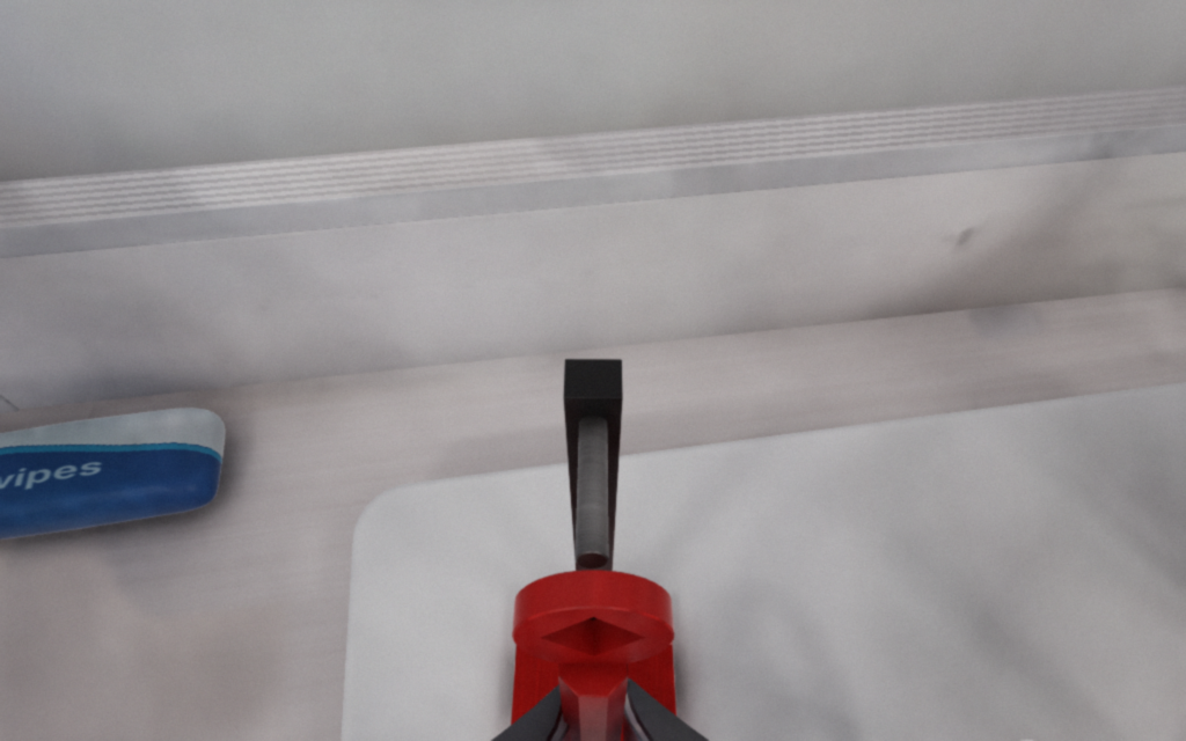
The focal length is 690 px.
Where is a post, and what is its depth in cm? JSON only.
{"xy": [590, 401], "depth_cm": 13.9}
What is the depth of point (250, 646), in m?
0.356
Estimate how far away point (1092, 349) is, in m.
0.464
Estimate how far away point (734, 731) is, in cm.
28.1
